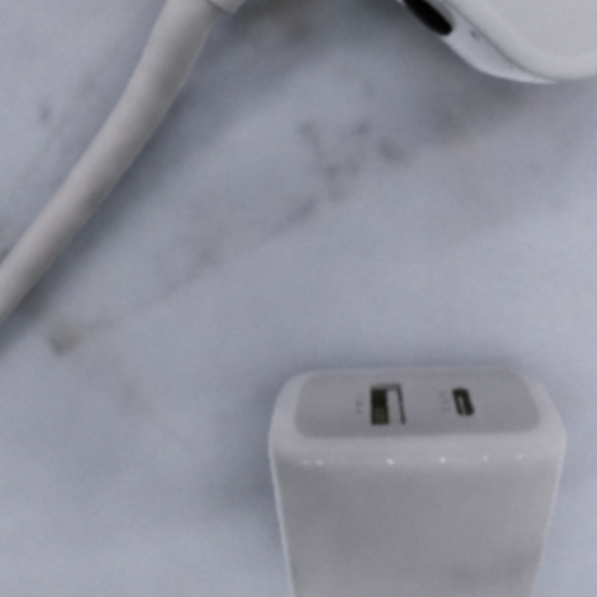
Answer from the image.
camera depth of the white wall charger plug @ (401, 538) = 90 millimetres
camera range to the spot at pixel (488, 445) = 84 millimetres
the spot at pixel (471, 469) distance from lens = 84 millimetres
lens-to-spot at pixel (495, 490) distance = 85 millimetres
sensor-to-spot at pixel (425, 514) distance = 88 millimetres
the spot at pixel (477, 416) camera depth = 91 millimetres
